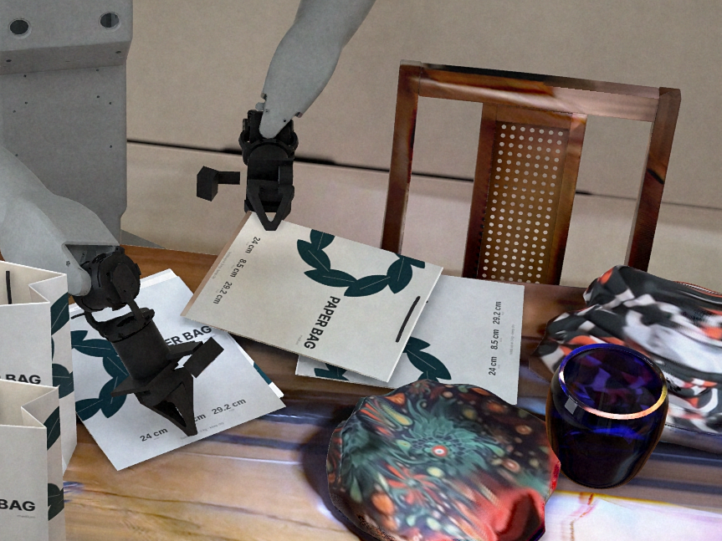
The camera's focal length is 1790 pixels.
**Quick check: the blue glass container at pixel (589, 427) wider than 0.085 metres? Return a boolean.**
true

